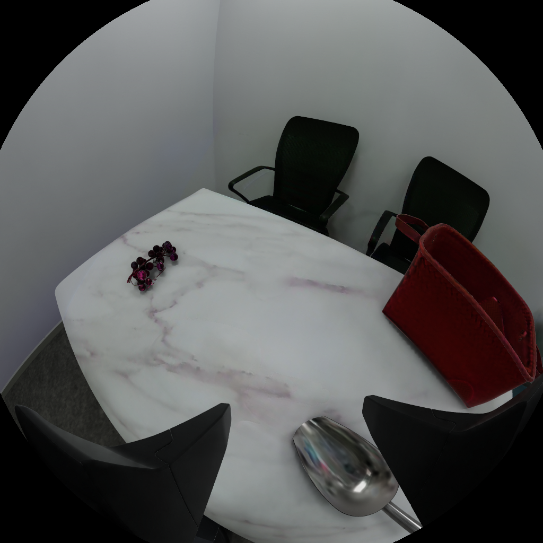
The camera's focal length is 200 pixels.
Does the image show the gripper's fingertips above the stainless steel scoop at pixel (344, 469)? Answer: Yes
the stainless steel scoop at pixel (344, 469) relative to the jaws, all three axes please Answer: Right: 0.094 meters, then down: 0.212 meters, then forward: 0.131 meters
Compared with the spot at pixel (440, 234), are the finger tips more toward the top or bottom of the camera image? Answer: Bottom
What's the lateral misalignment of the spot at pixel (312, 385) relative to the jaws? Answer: Right: 0.053 meters
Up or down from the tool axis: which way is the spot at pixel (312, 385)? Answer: Down
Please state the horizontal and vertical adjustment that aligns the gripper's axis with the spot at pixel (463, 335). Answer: Right: 0.310 meters, then down: 0.029 meters
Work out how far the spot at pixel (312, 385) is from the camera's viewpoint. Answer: 0.285 meters
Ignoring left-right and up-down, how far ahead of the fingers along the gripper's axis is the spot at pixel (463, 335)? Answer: 0.153 meters
